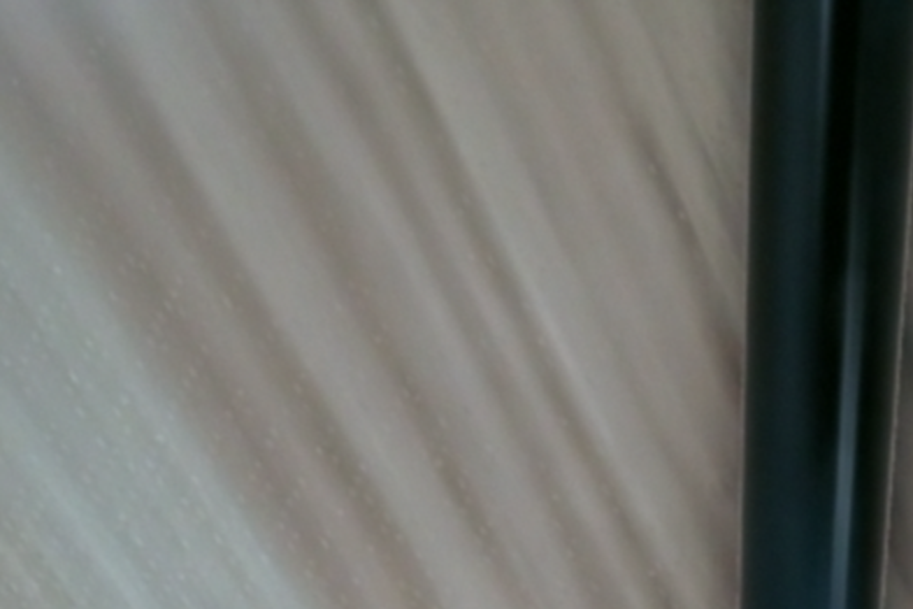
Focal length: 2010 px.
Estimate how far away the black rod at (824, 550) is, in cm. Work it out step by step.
Actual size ≈ 1.1 cm
Opposite edges: (739, 548), (887, 552)
Size in the image = √((887 - 739)² + (552 - 548)²) = 148 px
Distance = focal length · actual size / size in the image = 2010 · 1.1 / 148 = 14.9 cm
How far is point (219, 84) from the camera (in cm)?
14.2
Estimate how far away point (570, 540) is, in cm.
16.1
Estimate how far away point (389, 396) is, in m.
0.154
